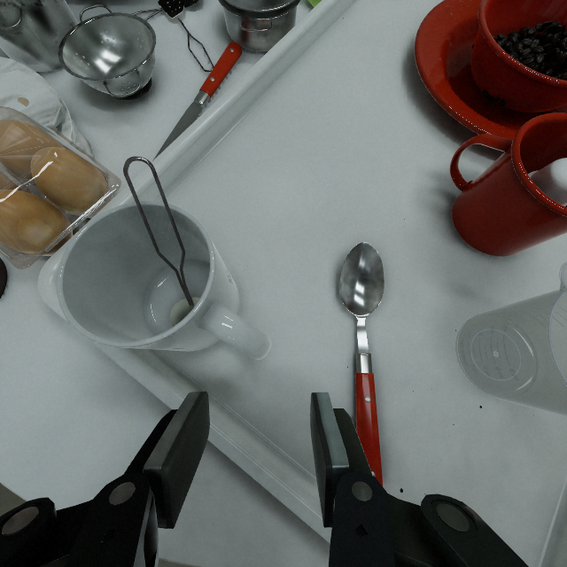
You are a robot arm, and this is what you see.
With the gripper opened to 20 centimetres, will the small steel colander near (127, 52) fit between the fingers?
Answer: yes
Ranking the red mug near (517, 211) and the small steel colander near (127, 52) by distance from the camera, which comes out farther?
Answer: the small steel colander
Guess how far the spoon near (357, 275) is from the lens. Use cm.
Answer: 22.8 centimetres
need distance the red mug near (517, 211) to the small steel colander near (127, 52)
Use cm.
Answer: 42.9 centimetres
